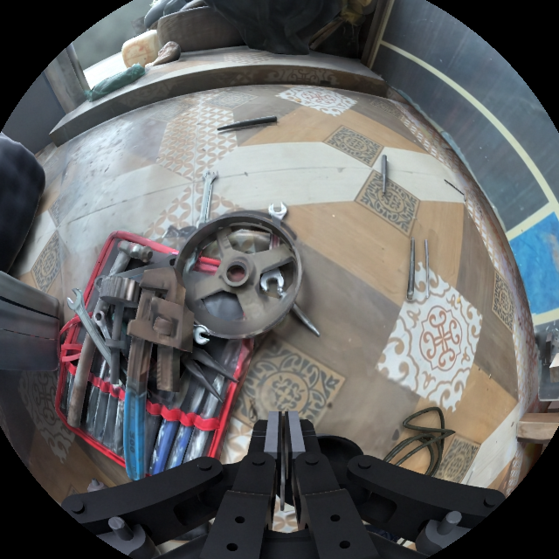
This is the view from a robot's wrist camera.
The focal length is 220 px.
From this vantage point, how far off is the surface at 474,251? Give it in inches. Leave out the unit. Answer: 12.6
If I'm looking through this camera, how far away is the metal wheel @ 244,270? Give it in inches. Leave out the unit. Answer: 10.0
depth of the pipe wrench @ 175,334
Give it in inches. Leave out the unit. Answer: 7.5
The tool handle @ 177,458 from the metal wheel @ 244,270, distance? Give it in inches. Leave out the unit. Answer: 9.7
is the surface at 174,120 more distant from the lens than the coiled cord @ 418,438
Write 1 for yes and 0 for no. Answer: 1
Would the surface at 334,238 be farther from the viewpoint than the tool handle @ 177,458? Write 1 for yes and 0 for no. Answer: 1
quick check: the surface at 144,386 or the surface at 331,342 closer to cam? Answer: surface at 144,386
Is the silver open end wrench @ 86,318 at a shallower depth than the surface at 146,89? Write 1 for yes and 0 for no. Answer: 1
